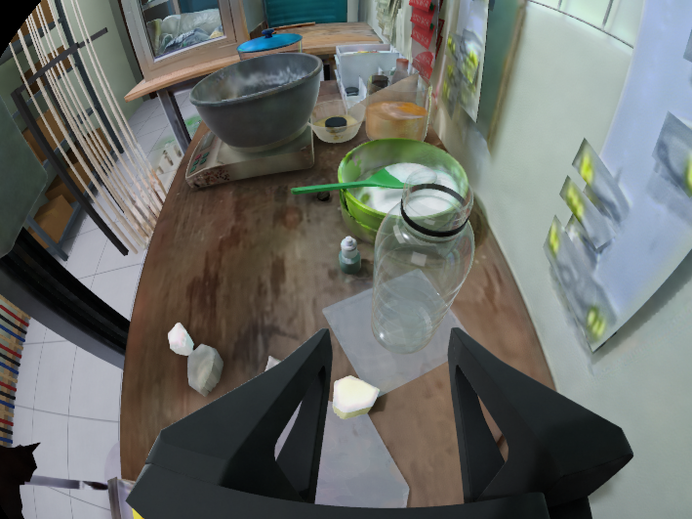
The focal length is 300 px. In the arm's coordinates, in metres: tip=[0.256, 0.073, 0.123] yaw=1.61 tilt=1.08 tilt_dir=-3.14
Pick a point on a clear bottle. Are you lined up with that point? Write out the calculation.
Clear bottle: pixel (407, 250)
Where the gripper would land if lowered straight down: (375, 402)
Error right in the picture: about 0.011 m
Error up in the picture: about 0.059 m
Picture right, in the arm's axes = (cos(yaw), sin(yaw)) = (cos(1.61), sin(1.61)) = (-0.039, 0.999)
Picture up, in the arm's axes = (-sin(yaw), cos(yaw)) = (-0.999, -0.039)
Move = error right * picture right + error up * picture up = 0.011 * (-0.039, 0.999) + 0.059 * (-0.999, -0.039) = (-0.059, 0.009) m
Goal = tip + move = (0.256, 0.073) + (-0.059, 0.009) = (0.197, 0.082) m
Distance to move = sqrt((-0.059)^2 + 0.009^2) = 0.060 m
Lined up (within 0.02 m)? 0.060 >= 0.02, so no
